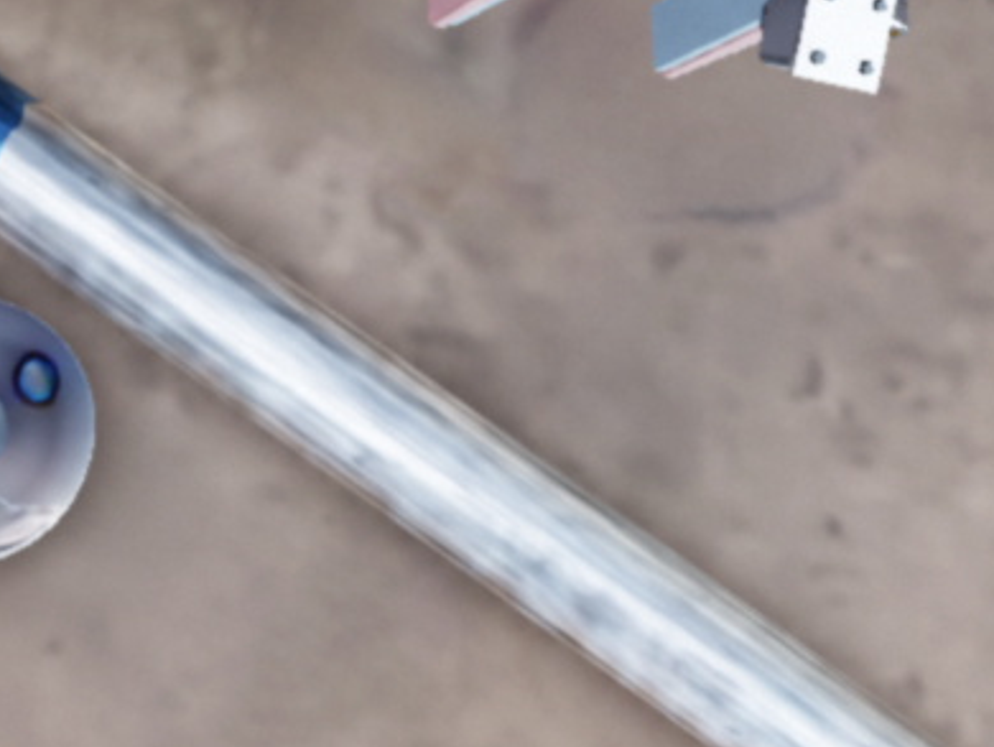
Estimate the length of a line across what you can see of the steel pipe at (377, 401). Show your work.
Actual size: about 4.5 cm
Edge pixels: (326, 473), (406, 362)
Size in pixels = sqrt((406 - 326)^2 + (473 - 362)^2) = 137 px
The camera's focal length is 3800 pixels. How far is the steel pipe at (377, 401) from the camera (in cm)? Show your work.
Distance from the camera = focal length * actual size / size in pixels = 3800 * 4.5 / 137 = 124.8 cm
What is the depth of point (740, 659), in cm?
122.7
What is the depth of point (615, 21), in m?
1.314
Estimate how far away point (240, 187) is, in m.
1.285
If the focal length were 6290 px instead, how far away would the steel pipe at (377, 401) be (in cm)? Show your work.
Distance from the camera = focal length * actual size / size in pixels = 6290 * 4.5 / 137 = 206.6 cm
